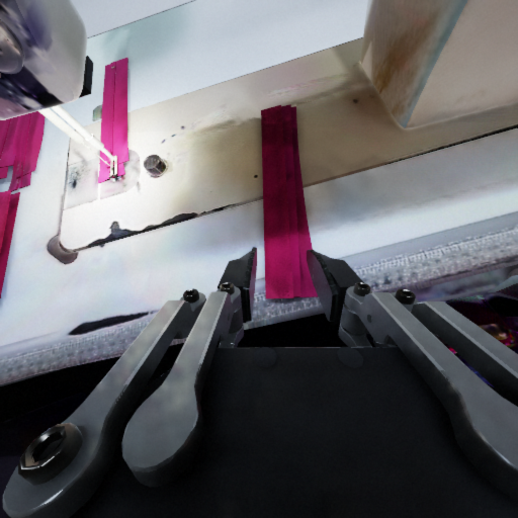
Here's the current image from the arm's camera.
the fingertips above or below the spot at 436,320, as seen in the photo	Above.
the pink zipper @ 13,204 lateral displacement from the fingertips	Left 0.318 metres.
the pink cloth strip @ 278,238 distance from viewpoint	0.162 metres.
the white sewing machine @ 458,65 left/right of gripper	Right.
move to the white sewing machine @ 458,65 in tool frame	Right 0.126 metres / up 0.124 metres / forward 0.061 metres.
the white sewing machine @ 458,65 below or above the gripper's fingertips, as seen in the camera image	Above.
